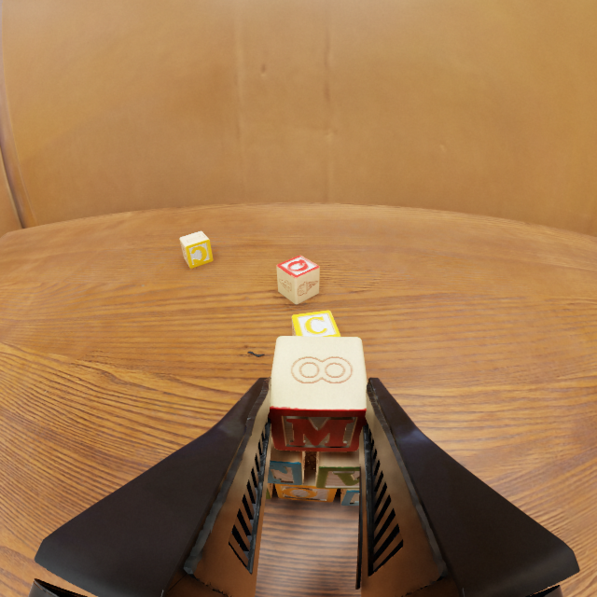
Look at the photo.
Question: Would you say the alphabet block seen at (305, 400) sits under 20 cm away from the camera?
[A] No [B] Yes
Answer: [B] Yes

Question: the depth at pixel (295, 588)?
[A] 9.8 cm [B] 15.0 cm
Answer: [A] 9.8 cm

Question: Where along the depth axis is pixel (479, 412), counting from the camera?
[A] 30.1 cm [B] 17.4 cm [C] 10.0 cm
Answer: [B] 17.4 cm

Question: Of the red topped block seen at (296, 289) and pixel (47, 440), is the latter farther from the camera?
[A] Yes [B] No
Answer: [B] No

Question: Answer this for the image: pixel (535, 466) closer to the camera than pixel (6, 131)?
[A] Yes [B] No
Answer: [A] Yes

Question: What's nearer the camera in this picture, pixel (313, 90) or pixel (490, 209)?
[A] pixel (313, 90) [B] pixel (490, 209)
Answer: [A] pixel (313, 90)

Question: Please compute the straight-line distance between the alphabet block seen at (305, 400) and the red topped block seen at (296, 289).
[A] 18.5 cm [B] 59.7 cm [C] 40.4 cm [D] 27.4 cm
Answer: [A] 18.5 cm

